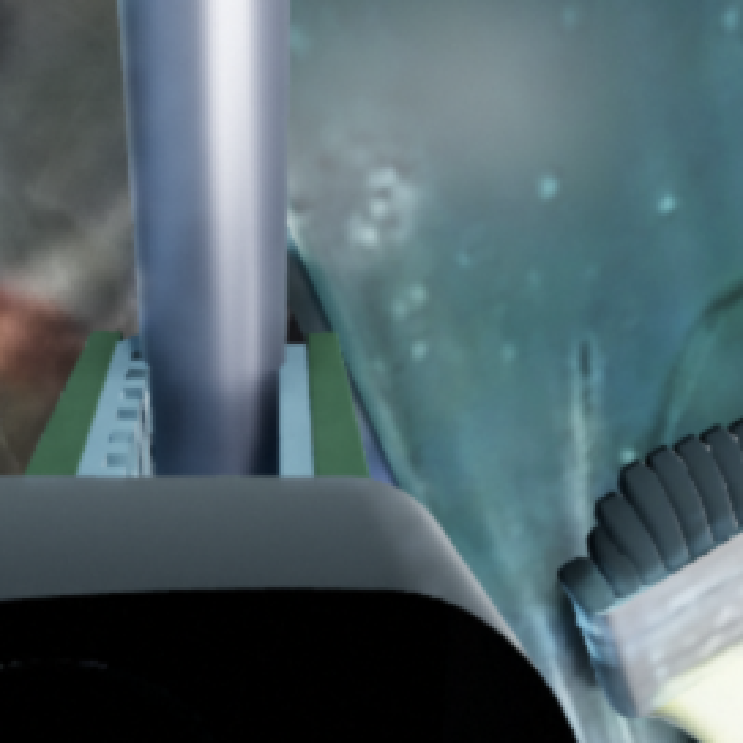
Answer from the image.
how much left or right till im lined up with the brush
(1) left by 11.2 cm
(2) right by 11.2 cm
(2) right by 11.2 cm

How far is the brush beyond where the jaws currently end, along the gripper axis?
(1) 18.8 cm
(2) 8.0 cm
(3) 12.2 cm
(2) 8.0 cm

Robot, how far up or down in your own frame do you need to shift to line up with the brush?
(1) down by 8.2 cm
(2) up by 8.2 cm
(1) down by 8.2 cm

